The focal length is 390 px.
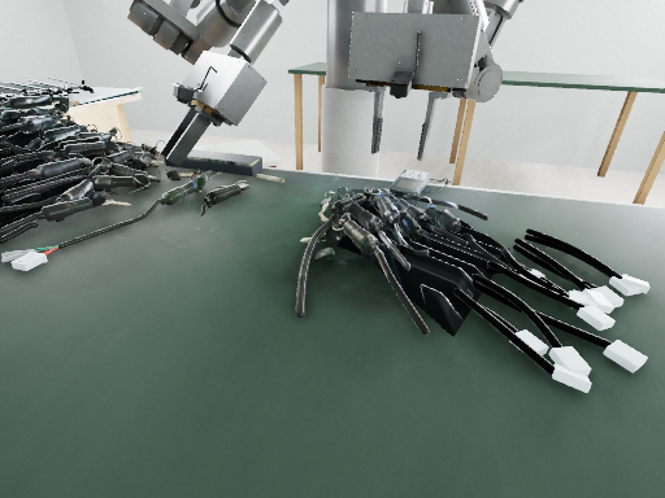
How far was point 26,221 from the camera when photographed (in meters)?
0.489

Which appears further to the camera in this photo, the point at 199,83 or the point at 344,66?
the point at 344,66

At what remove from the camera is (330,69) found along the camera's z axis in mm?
915

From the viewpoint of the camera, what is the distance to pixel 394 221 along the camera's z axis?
0.471 meters

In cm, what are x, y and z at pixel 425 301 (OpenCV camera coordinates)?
(9.1, 5.1, 37.7)

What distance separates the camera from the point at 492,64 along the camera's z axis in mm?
656

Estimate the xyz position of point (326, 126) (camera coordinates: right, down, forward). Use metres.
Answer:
(-0.015, -0.309, 0.973)

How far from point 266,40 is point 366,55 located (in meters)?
0.187

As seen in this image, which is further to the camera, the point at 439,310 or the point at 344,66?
the point at 344,66

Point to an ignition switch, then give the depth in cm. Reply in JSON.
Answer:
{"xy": [46, 171], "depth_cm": 54.6}

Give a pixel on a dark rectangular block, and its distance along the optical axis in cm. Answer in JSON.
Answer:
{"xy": [199, 160], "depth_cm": 71.7}

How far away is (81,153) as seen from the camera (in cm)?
60.9

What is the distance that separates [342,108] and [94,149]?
1.761 feet

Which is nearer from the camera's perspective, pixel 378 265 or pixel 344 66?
pixel 378 265

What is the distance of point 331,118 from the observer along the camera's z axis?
0.950 m

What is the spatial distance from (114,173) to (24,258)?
0.781ft

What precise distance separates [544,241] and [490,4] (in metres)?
0.443

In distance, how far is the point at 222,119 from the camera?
589 mm

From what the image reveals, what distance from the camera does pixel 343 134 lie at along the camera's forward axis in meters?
0.952
